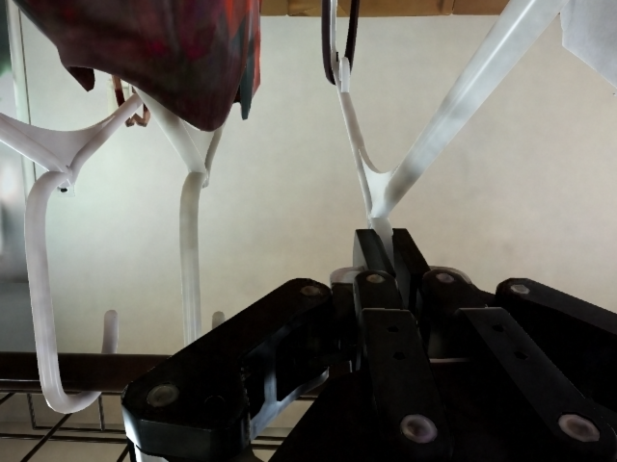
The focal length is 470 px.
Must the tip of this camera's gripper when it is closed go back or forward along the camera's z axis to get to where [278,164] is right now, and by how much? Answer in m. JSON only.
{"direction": "forward", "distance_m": 1.722}

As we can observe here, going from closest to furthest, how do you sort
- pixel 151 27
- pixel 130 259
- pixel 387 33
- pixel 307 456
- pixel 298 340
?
pixel 307 456
pixel 151 27
pixel 298 340
pixel 387 33
pixel 130 259

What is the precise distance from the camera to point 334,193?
190.9 centimetres

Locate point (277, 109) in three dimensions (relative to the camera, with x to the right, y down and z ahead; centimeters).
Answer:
(-12.5, -48.6, 186.0)

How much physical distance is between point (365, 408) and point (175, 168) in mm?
1930

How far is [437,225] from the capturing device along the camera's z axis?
1917 mm

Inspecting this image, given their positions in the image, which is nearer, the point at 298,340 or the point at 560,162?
the point at 298,340

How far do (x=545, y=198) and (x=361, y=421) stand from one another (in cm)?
204.1

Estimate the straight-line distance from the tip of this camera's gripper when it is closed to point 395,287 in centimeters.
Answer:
5.1

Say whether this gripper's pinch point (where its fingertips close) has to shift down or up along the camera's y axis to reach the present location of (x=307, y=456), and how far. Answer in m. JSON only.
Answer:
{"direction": "down", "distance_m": 0.028}

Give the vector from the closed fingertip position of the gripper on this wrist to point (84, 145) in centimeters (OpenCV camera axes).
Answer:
(-12.3, -4.6, 2.8)

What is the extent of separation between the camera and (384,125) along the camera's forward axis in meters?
1.86

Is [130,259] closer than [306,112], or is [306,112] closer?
[306,112]

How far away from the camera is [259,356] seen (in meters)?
0.10

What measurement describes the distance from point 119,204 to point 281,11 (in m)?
1.01

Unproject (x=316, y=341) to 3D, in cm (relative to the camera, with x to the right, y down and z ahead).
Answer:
(0.2, 2.9, 12.2)

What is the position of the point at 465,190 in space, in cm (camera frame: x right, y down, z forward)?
(63.4, -16.6, 188.9)

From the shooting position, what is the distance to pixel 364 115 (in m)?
1.85

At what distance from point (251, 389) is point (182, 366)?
0.03 metres

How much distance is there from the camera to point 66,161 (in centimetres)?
18.9

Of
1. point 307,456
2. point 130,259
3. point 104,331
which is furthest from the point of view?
point 130,259

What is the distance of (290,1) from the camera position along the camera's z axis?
1.65 meters

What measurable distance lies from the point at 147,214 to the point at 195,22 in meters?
1.94

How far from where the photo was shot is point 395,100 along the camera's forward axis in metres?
1.84

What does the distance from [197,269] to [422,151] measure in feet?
0.31

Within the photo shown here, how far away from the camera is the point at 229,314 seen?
6.591 ft
